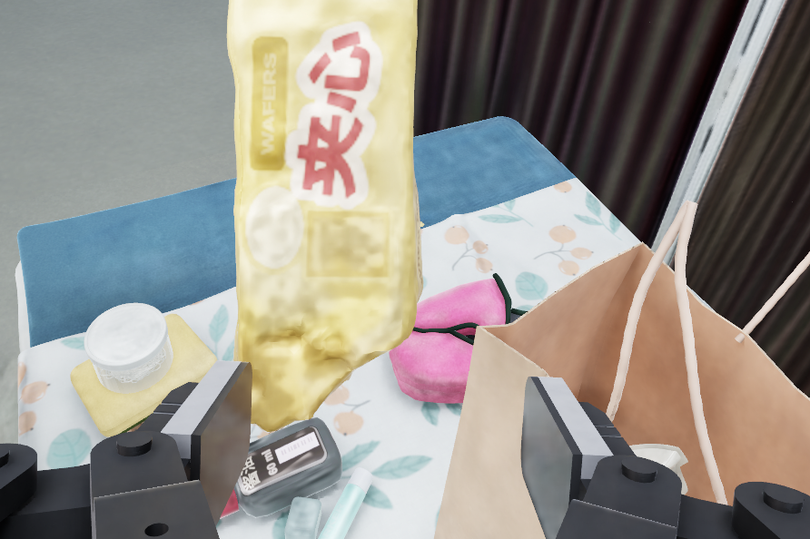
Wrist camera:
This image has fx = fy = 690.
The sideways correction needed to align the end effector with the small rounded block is 6.7 centimeters to the left.
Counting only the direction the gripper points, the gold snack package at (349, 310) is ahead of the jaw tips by 2.6 centimeters.
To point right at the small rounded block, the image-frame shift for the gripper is down.
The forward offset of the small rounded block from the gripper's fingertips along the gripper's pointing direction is 31.3 centimeters.
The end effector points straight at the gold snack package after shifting 1.0 centimeters to the left and 1.6 centimeters up.
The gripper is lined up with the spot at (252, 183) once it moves 3.4 centimeters to the left and 4.7 centimeters up.
